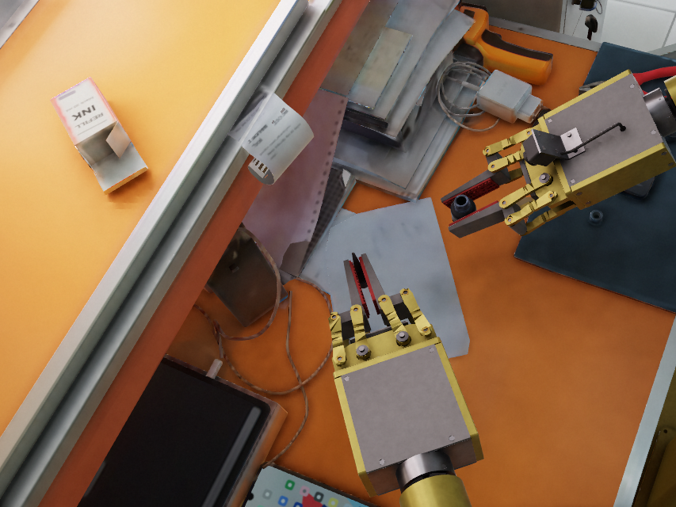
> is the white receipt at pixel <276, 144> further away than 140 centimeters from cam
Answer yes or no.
no
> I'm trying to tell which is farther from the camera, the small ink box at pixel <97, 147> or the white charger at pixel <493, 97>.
the white charger
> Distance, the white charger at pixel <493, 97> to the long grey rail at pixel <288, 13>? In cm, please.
36.7 centimeters
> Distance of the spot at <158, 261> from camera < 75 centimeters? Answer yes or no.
yes
